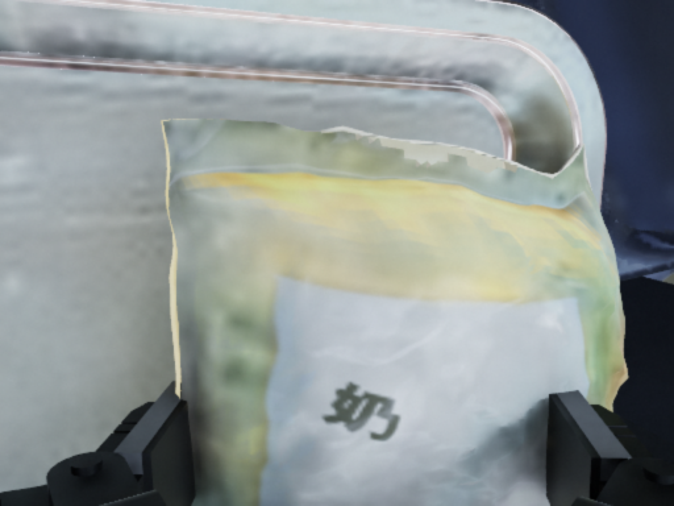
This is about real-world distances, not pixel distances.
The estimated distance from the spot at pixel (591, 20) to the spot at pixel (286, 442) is 295mm.
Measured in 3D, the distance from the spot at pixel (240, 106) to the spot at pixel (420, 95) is 52mm.
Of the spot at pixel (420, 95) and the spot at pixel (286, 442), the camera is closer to the spot at pixel (286, 442).
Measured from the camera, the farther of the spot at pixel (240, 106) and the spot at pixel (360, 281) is the spot at pixel (240, 106).
